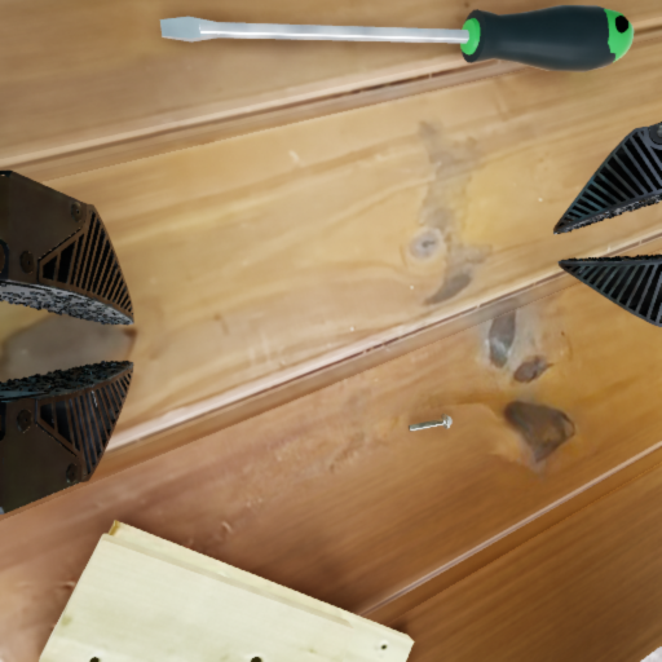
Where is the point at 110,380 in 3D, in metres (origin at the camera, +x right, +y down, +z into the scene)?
(-0.066, 0.015, 0.170)

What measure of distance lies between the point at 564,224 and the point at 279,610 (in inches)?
8.11

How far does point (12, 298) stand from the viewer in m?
0.157

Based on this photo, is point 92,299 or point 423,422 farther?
point 423,422

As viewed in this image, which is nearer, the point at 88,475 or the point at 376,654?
the point at 88,475

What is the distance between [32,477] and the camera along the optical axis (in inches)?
5.12

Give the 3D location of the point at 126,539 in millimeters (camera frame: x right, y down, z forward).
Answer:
(-84, 85, 231)

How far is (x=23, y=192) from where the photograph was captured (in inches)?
4.97

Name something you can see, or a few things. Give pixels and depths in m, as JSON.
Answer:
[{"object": "drilled wooden board", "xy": [362, 645], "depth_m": 0.266}]

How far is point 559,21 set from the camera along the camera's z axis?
0.282 metres

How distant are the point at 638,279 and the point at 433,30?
0.503 feet

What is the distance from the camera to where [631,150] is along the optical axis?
214mm

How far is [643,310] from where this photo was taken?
22.3cm

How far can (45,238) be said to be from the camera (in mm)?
134

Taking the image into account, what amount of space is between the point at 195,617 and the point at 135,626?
2.4 centimetres

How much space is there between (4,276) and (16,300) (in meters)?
0.044

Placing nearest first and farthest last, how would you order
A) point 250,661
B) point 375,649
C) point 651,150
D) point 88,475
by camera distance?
point 88,475
point 651,150
point 250,661
point 375,649

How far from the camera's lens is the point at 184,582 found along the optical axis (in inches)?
9.08
